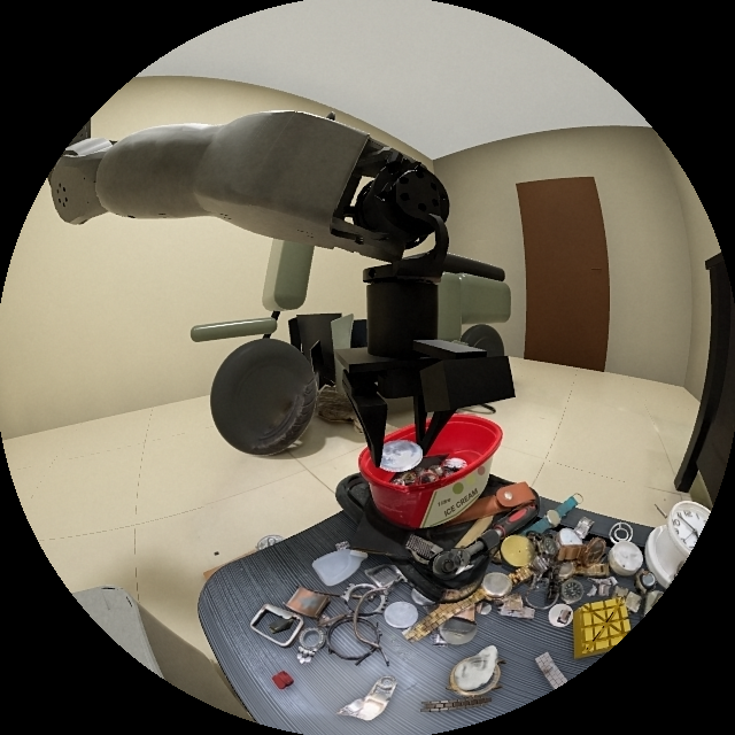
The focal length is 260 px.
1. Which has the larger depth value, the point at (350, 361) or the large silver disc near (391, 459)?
the large silver disc near (391, 459)
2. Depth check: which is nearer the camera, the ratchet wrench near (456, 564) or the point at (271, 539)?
the ratchet wrench near (456, 564)
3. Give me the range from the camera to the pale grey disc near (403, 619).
approx. 14.1 centimeters
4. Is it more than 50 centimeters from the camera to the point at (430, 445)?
nope
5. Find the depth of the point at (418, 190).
approx. 14.3 centimeters
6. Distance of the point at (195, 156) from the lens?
approx. 11.7 centimeters
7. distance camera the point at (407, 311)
approx. 17.2 centimeters
